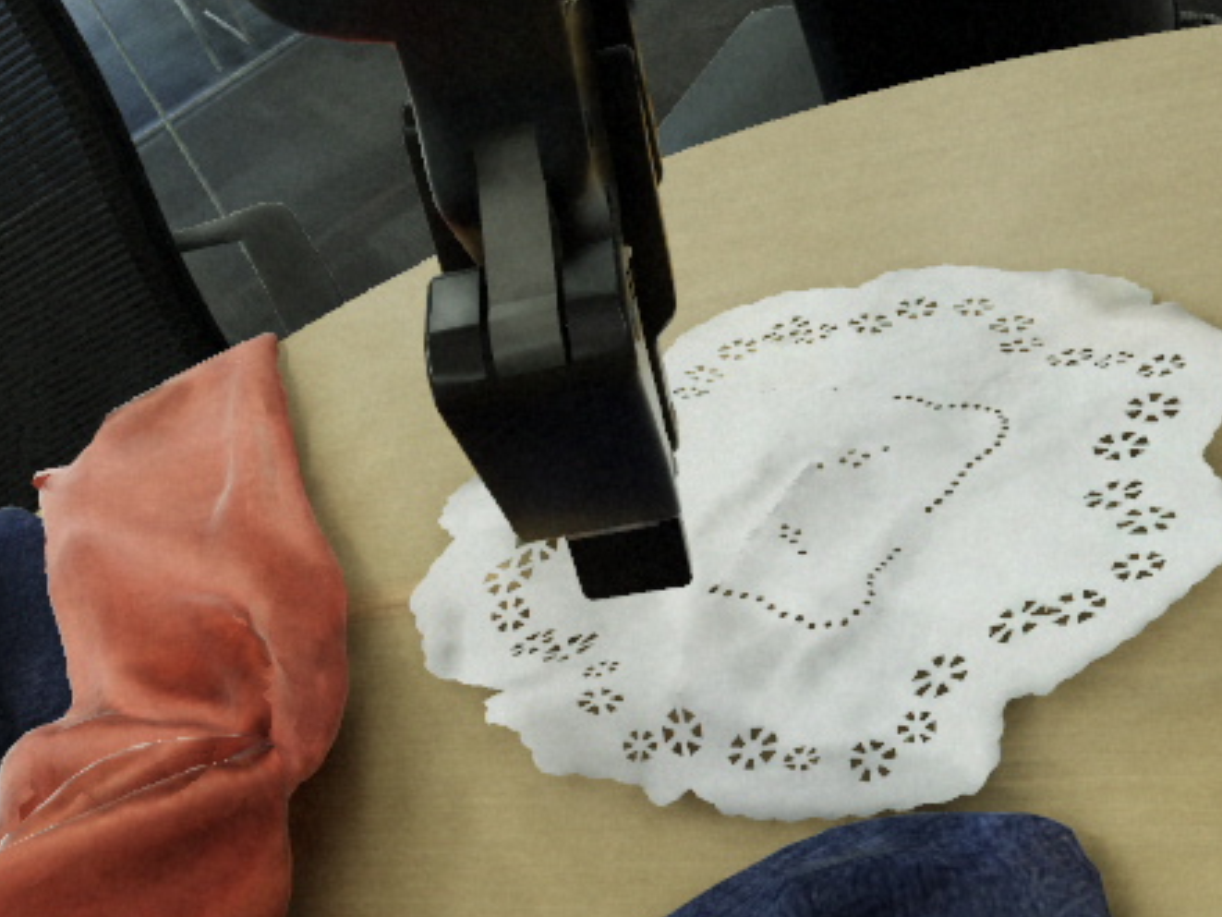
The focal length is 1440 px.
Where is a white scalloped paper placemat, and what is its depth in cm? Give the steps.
Pixel: (929, 605)
Opposite edges: (418, 630), (1221, 479)
Span in pixels = sqrt((1221 - 418)^2 + (630 - 479)^2) = 817 px
Real span: about 22.6 cm
Depth = focal length * real span / span in pixels = 1440 * 22.6 / 817 = 39.8 cm
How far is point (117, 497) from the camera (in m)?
0.576
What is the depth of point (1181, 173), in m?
0.474
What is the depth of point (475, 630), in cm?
44.4
